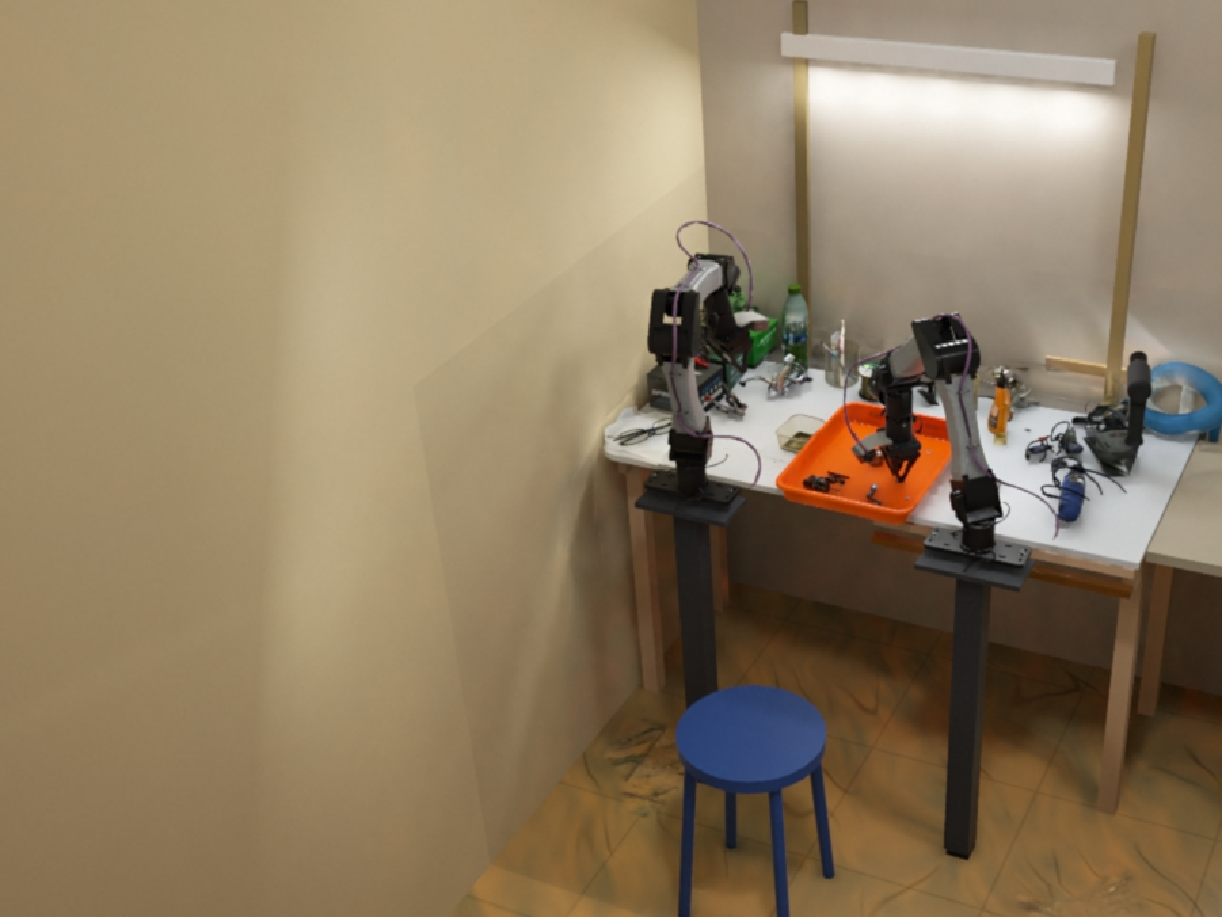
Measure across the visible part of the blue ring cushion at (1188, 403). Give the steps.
Real size ~ 15.7 cm
Edge pixels: (1183, 436), (1194, 365)
Size in pixels = sqrt((1194 - 1183)**2 + (436 - 365)**2) = 72 px
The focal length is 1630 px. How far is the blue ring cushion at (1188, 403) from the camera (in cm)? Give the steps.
Distance = focal length * real size / size in pixels = 1630 * 15.7 / 72 = 355.4 cm
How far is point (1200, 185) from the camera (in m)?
3.36
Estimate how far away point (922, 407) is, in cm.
373.7
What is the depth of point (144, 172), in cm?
227.1
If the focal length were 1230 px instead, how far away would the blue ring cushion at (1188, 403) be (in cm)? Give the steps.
Distance = focal length * real size / size in pixels = 1230 * 15.7 / 72 = 268.2 cm
